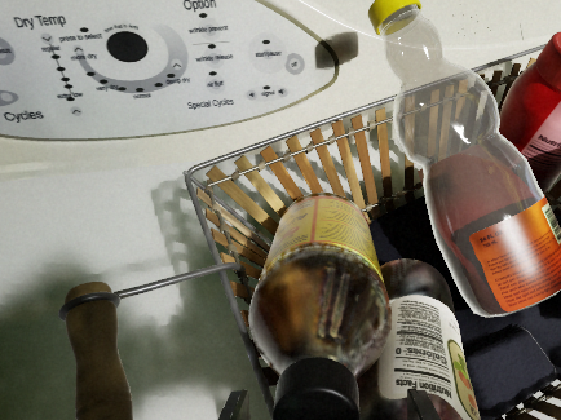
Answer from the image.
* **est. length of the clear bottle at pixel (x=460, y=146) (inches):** 8.3
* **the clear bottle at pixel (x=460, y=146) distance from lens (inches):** 10.1
